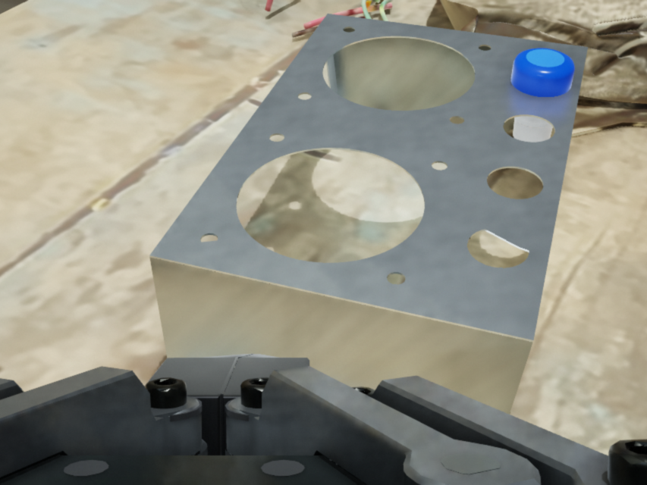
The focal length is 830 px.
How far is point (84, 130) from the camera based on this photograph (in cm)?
47.1

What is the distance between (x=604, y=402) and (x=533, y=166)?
0.096 meters

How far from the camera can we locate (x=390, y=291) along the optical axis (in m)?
0.278

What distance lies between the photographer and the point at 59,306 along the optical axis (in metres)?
0.362

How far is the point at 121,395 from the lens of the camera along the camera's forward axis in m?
0.096

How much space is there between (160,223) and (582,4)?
27.2 centimetres

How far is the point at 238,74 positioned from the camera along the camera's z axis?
1.699 feet

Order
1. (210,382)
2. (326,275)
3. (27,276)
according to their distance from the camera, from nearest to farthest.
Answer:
(210,382), (326,275), (27,276)

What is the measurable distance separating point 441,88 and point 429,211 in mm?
159

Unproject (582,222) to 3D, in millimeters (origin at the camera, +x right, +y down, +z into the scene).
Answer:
(125, -10, 403)

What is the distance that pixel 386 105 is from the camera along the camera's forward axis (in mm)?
471

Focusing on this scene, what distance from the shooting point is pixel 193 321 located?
0.997 ft

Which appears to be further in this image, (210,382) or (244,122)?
(244,122)

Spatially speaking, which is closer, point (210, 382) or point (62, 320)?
point (210, 382)

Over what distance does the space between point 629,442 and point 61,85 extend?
1.628 ft

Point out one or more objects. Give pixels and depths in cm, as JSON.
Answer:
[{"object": "blue indicator lamp", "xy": [527, 79], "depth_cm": 37.0}]

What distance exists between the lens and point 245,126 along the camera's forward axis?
14.04 inches

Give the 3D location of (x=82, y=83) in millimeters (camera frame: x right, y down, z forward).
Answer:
(-150, -99, 512)
